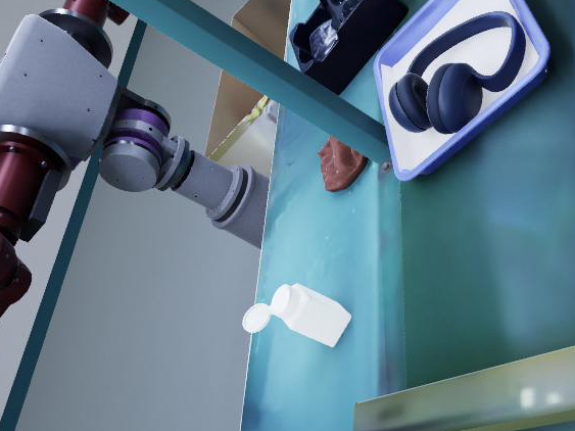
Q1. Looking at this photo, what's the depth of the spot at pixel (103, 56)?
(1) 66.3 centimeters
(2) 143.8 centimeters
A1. 2

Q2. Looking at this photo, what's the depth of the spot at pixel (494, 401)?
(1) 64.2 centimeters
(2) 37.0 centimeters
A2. 1

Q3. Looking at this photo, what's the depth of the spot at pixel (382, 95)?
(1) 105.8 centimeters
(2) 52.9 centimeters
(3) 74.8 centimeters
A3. 1

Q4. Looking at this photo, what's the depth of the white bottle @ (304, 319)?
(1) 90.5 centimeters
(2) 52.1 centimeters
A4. 1

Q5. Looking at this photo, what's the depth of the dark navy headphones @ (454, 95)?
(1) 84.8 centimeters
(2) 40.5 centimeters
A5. 1

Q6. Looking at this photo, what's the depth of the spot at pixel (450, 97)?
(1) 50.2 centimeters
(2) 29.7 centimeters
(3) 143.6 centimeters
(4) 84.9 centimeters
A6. 4

